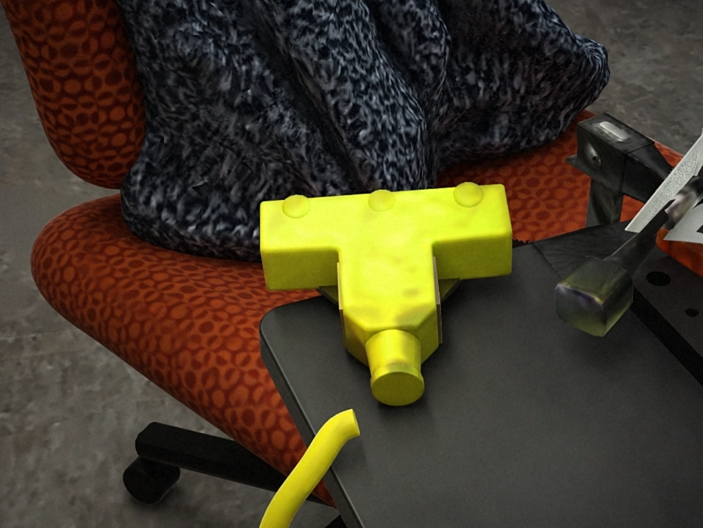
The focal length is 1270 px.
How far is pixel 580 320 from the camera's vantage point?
1.673 feet

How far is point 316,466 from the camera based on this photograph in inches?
18.48

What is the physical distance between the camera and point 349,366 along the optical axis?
52.7cm

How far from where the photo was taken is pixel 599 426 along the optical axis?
1.630ft

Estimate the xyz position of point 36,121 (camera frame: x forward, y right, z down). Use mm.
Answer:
(2196, -547, -247)

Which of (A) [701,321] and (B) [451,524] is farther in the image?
(A) [701,321]

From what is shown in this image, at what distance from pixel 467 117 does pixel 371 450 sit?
2.163 feet

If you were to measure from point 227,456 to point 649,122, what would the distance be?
44.92 inches

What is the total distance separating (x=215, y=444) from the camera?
4.563ft

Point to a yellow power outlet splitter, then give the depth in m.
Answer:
[374, 288], 0.517 m

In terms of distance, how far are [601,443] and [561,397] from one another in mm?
29

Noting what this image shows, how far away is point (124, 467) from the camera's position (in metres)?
1.529

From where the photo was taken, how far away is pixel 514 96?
1094mm

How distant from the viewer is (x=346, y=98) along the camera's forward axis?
0.925 m

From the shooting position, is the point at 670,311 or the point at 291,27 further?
the point at 291,27

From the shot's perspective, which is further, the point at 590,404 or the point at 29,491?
the point at 29,491

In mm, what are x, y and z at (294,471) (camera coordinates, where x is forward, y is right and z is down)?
(472, -21, 77)

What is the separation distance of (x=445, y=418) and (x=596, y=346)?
7.9cm
